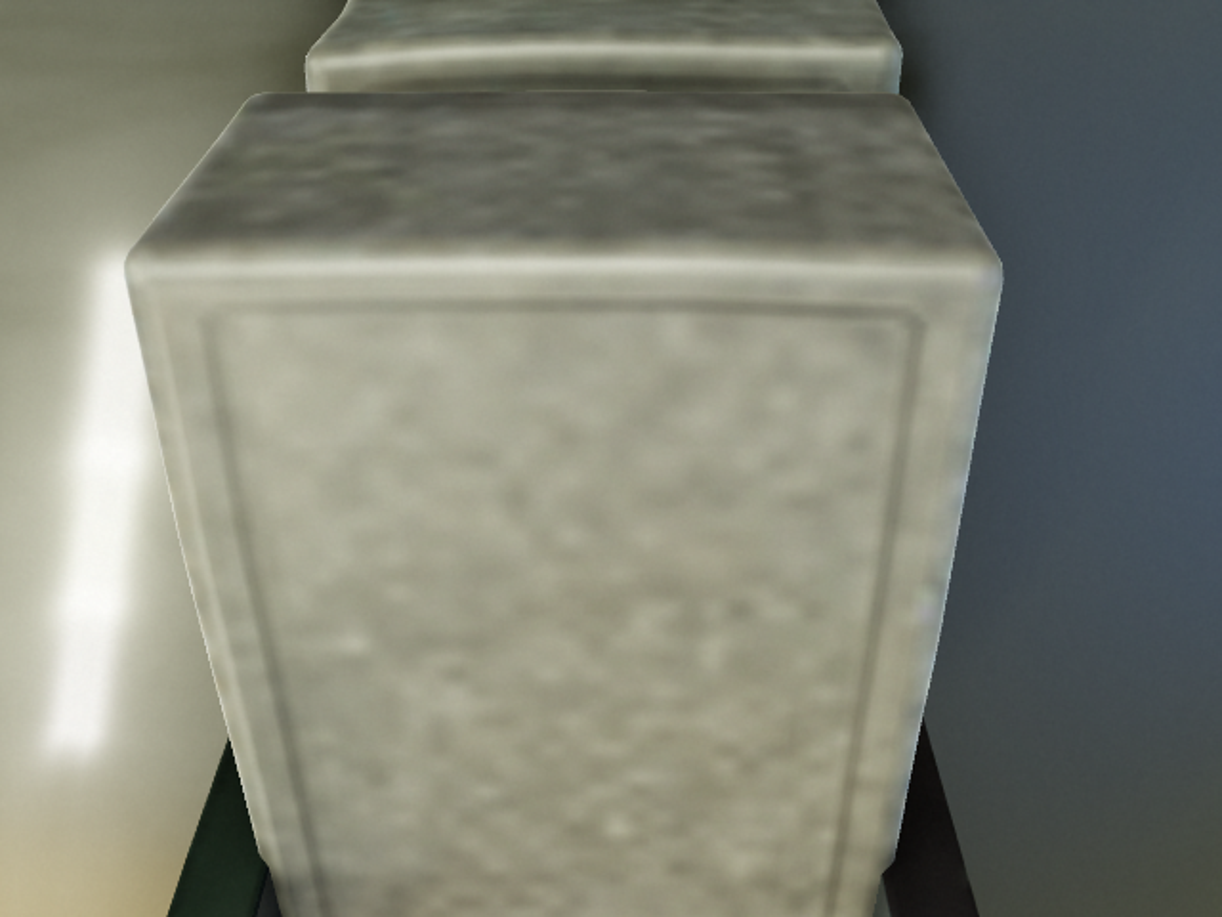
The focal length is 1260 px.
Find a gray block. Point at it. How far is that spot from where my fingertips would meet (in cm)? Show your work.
Where the fingertips would meet: at (584, 721), depth ≈ 12.5 cm
Gray block: at (442, 608), depth ≈ 8.3 cm
Forward = object depth - fingertip depth = 8.3 - 12.5 = -4.2 cm
Right of the fingertips ≈ -0.9 cm
Down from the fingertips ≈ -1.6 cm
Total distance = sqrt(forward^2 + right^2 + down^2) = sqrt((-4.2)^2 + (-0.9)^2 + (-1.6)^2) = 4.6 cm
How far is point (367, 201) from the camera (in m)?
0.07
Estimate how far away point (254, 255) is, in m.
0.07
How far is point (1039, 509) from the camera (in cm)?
16.1
